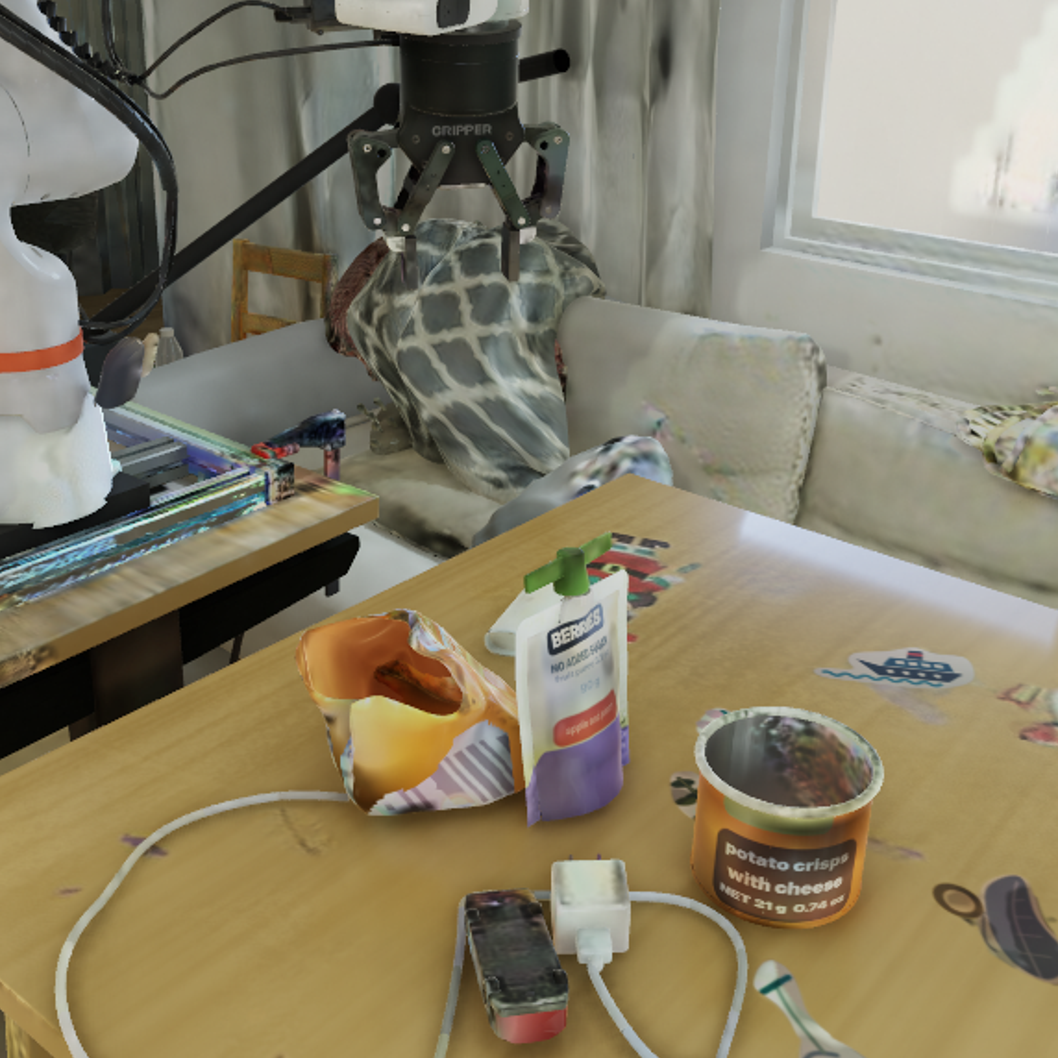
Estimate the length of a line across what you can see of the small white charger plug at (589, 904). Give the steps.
True size: about 3.2 cm
Opposite edges: (551, 904), (630, 904)
Apparent size = 630 - 551 = 79 px
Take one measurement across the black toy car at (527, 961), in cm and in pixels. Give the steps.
True size: about 3.2 cm
Opposite edges: (476, 974), (556, 954)
Apparent size = sqrt((556 - 476)^2 + (974 - 954)^2) = 82 px
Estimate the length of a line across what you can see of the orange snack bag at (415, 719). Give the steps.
True size: about 9.7 cm
Opposite edges: (390, 610), (436, 809)
Apparent size = sqrt((436 - 390)^2 + (809 - 610)^2) = 204 px
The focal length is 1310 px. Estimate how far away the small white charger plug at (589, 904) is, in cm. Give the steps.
Depth = focal length * true size / apparent size = 1310 * 3.2 / 79 = 53.1 cm
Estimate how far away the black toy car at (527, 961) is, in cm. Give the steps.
Depth = focal length * true size / apparent size = 1310 * 3.2 / 82 = 51.1 cm
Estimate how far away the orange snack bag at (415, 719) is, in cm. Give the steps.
Depth = focal length * true size / apparent size = 1310 * 9.7 / 204 = 62.3 cm
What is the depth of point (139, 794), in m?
0.637
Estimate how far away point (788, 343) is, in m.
2.204
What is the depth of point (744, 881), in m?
0.566
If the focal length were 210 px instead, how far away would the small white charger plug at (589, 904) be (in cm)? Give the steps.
Depth = focal length * true size / apparent size = 210 * 3.2 / 79 = 8.5 cm
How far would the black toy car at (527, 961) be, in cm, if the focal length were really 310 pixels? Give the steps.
Depth = focal length * true size / apparent size = 310 * 3.2 / 82 = 12.1 cm
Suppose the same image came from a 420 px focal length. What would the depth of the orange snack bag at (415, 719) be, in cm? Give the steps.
Depth = focal length * true size / apparent size = 420 * 9.7 / 204 = 20.0 cm
